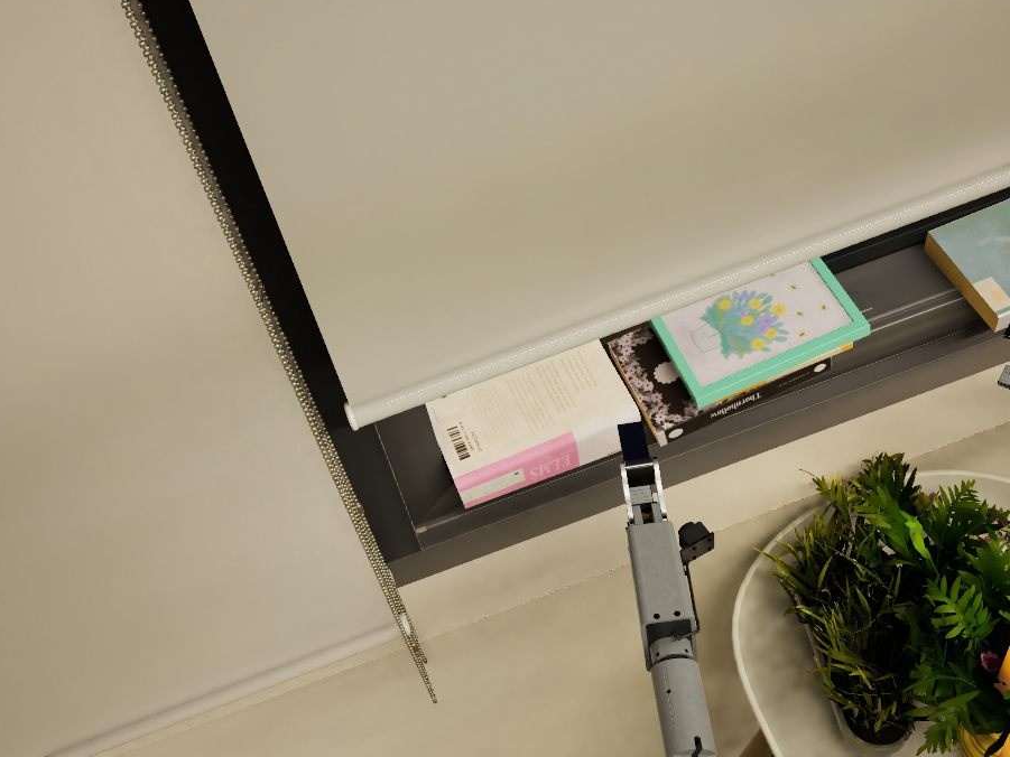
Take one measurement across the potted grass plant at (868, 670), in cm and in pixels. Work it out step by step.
Actual span ≈ 22.0 cm
Edge pixels: (801, 535), (905, 743)
Span in pixels = √((905 − 801)² + (743 − 535)²) = 233 px
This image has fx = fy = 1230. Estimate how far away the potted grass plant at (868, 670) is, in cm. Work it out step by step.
Depth = focal length × actual span / span in pixels = 1230 × 22.0 / 233 = 116.1 cm
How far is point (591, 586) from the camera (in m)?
1.33
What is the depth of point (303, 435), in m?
0.94
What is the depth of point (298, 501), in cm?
100.1
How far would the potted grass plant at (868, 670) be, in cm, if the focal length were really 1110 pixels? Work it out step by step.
Depth = focal length × actual span / span in pixels = 1110 × 22.0 / 233 = 104.8 cm
